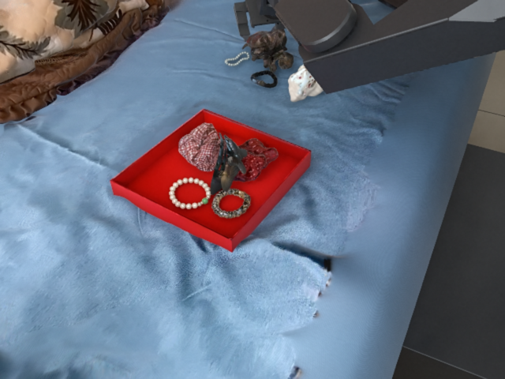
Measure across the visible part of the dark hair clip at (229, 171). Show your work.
Physical size ≈ 8.2 cm
Edge pixels: (226, 191), (234, 142)
Size in pixels = √((234 - 226)² + (191 - 142)²) = 50 px
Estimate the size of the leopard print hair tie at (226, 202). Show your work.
Physical size ≈ 5.9 cm
Edge pixels: (213, 200), (248, 207)
Size in pixels = √((248 - 213)² + (207 - 200)²) = 36 px
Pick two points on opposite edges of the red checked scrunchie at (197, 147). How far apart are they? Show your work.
Physical size ≈ 6.8 cm
Edge pixels: (189, 162), (217, 134)
Size in pixels = √((217 - 189)² + (162 - 134)²) = 40 px
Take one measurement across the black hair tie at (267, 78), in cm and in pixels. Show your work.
Physical size ≈ 5.8 cm
Edge pixels: (251, 76), (277, 80)
Size in pixels = √((277 - 251)² + (80 - 76)²) = 26 px
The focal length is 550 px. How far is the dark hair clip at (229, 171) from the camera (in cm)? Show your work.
Depth = focal length × physical size / size in pixels = 550 × 8.2 / 50 = 90.2 cm
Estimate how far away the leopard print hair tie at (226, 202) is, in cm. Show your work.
Depth = focal length × physical size / size in pixels = 550 × 5.9 / 36 = 90.1 cm
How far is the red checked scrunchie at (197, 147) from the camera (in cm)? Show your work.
Depth = focal length × physical size / size in pixels = 550 × 6.8 / 40 = 93.5 cm
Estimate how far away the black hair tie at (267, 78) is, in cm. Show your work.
Depth = focal length × physical size / size in pixels = 550 × 5.8 / 26 = 122.7 cm
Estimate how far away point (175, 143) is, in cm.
100.0
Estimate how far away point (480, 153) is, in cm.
131.4
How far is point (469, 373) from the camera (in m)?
0.922
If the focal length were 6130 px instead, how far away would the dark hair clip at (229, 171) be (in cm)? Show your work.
Depth = focal length × physical size / size in pixels = 6130 × 8.2 / 50 = 1005.3 cm
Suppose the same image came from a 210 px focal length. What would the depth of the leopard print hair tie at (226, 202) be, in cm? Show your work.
Depth = focal length × physical size / size in pixels = 210 × 5.9 / 36 = 34.4 cm
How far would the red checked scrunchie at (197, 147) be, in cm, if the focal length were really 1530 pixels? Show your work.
Depth = focal length × physical size / size in pixels = 1530 × 6.8 / 40 = 260.1 cm
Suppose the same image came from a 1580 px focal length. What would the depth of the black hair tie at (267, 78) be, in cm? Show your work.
Depth = focal length × physical size / size in pixels = 1580 × 5.8 / 26 = 352.5 cm
